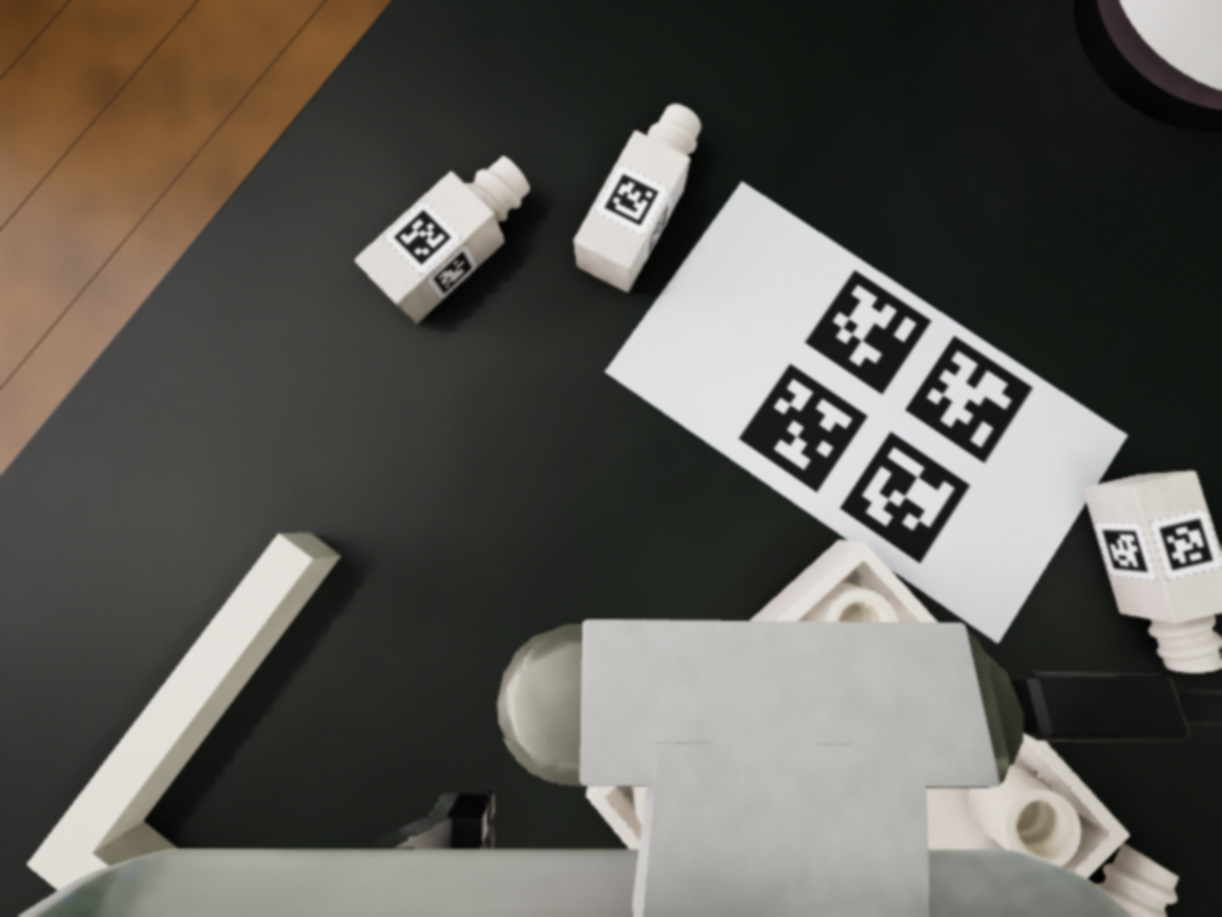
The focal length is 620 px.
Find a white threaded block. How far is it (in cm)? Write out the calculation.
Position in the image: (447, 257)
Endpoints: (385, 292), (518, 168)
Apparent span = sqrt((518 - 385)^2 + (292 - 168)^2) = 182 px
Physical span: about 8.7 cm
Depth = focal length * physical span / apparent span = 620 * 8.7 / 182 = 29.6 cm
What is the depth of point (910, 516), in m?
0.30
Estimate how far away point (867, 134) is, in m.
0.33
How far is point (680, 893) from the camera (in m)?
0.09
